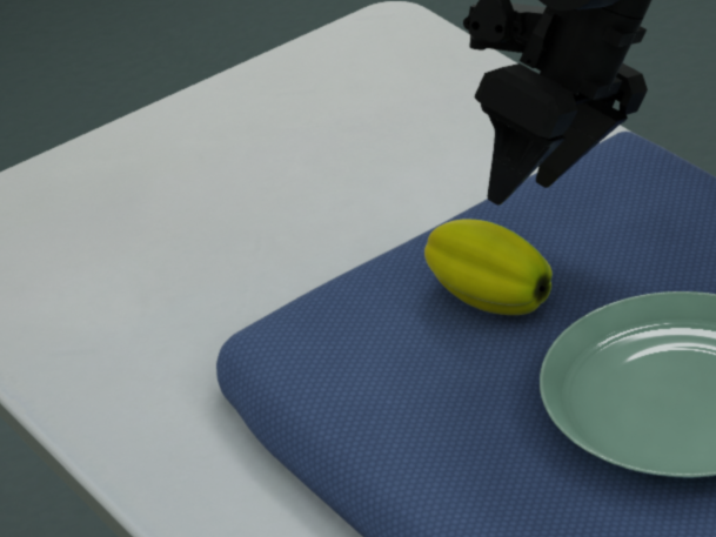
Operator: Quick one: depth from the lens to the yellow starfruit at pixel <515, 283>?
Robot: 5.2 ft
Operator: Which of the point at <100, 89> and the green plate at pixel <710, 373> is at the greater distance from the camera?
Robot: The point at <100, 89>
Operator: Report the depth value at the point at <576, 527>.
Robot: 4.7 ft
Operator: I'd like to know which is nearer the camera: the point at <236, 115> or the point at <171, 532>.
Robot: The point at <171, 532>
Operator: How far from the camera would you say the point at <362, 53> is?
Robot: 6.7 ft
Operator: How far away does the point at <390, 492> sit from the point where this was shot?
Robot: 4.9 ft
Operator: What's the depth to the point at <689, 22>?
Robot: 11.4 ft
